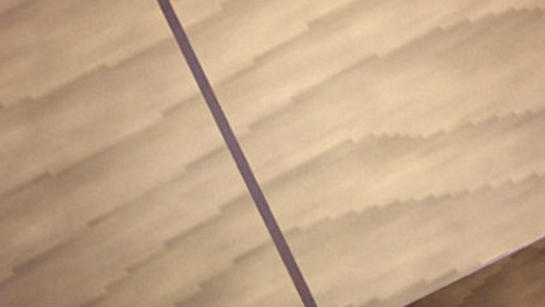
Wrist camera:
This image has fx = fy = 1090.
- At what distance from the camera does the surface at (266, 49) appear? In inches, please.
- 3.1 in
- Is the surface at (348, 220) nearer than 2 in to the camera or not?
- no
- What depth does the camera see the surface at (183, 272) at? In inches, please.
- 3.0 in
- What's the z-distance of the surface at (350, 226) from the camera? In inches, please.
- 3.0 in
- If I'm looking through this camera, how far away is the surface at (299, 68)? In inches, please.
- 3.1 in
